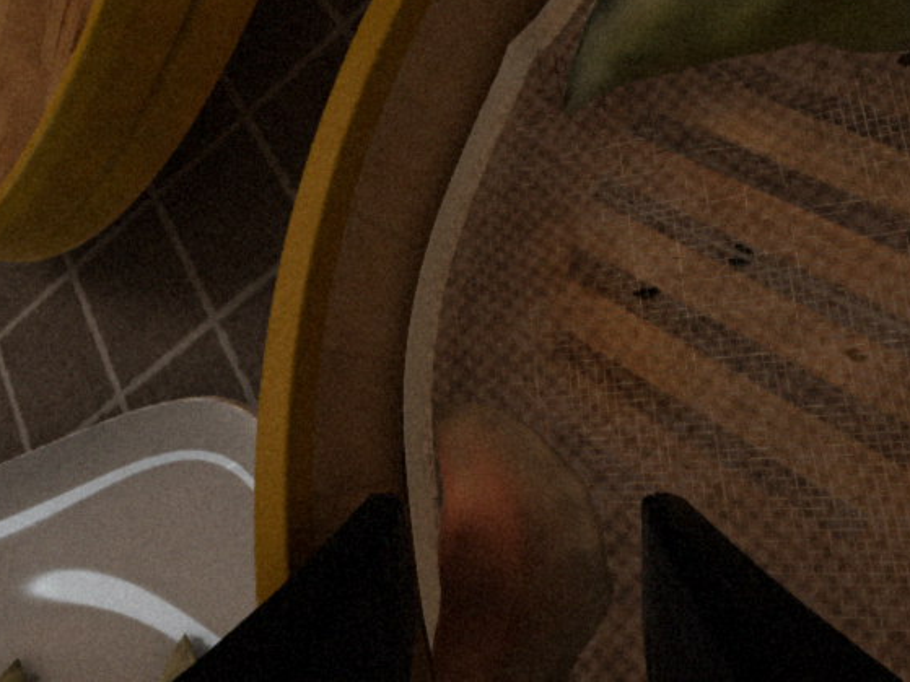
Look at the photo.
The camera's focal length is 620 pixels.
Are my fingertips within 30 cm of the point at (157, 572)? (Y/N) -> Y
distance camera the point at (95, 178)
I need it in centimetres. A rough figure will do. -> It's 13 cm away.
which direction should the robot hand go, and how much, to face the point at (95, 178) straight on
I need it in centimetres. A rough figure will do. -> The offset is 9 cm left and 4 cm up.
